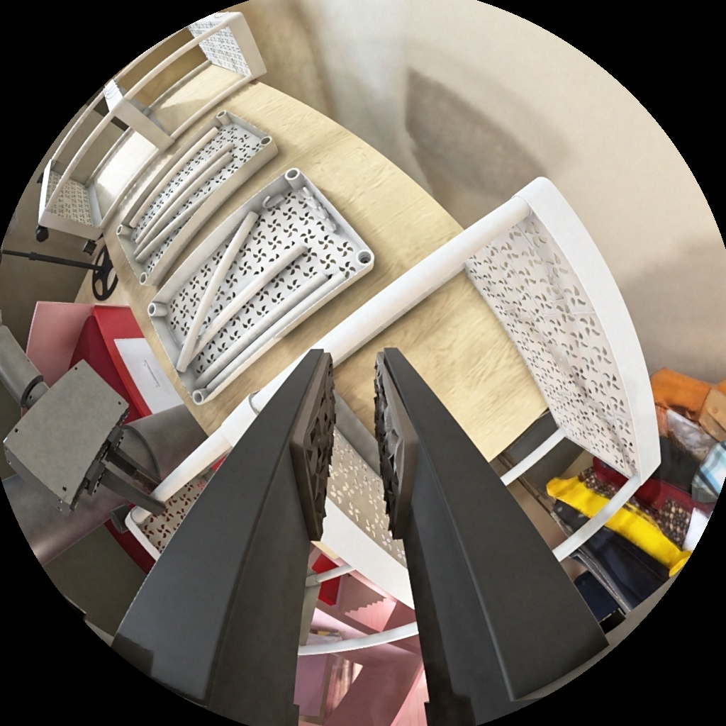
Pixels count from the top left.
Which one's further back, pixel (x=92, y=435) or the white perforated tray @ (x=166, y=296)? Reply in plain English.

Between pixel (x=92, y=435) and the white perforated tray @ (x=166, y=296), the more distant from the lens is the white perforated tray @ (x=166, y=296).

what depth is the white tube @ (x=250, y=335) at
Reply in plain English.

The white tube @ (x=250, y=335) sits 33.8 cm from the camera.

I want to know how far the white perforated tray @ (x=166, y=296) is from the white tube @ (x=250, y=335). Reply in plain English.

The distance from the white perforated tray @ (x=166, y=296) to the white tube @ (x=250, y=335) is 19.2 cm.

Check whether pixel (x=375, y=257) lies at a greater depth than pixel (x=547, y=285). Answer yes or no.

Yes

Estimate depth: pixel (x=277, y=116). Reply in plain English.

Pixel (x=277, y=116) is at a depth of 31.9 cm.

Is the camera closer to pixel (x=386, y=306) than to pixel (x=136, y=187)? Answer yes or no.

Yes

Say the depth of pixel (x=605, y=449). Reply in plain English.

Measured from the camera, pixel (x=605, y=449) is 21.4 cm away.

